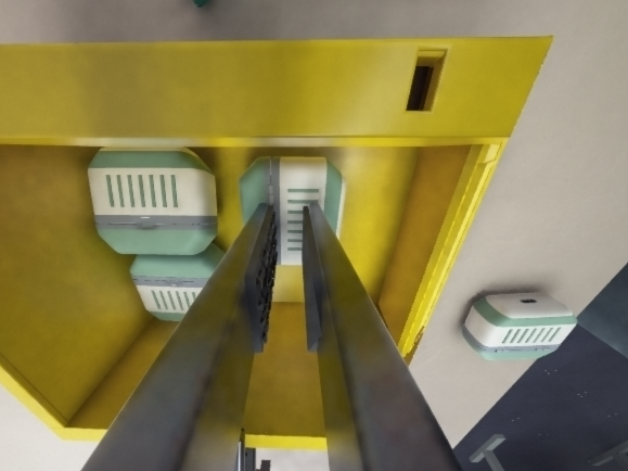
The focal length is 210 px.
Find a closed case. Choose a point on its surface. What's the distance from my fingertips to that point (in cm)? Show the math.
Where the fingertips would meet: pixel (289, 232), depth ≈ 9.1 cm
Closed case: pixel (157, 213), depth ≈ 8.5 cm
Ahead = object depth − fingertip depth = 8.5 − 9.1 = -0.6 cm
Right of the fingertips ≈ -5.2 cm
Down from the fingertips ≈ -0.7 cm
Total distance = √(ahead² + right² + down²) = √((-0.6)² + (-5.2)² + (-0.7)²) = 5.3 cm
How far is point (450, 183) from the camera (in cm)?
7.3
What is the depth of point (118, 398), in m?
0.09
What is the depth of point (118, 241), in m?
0.09
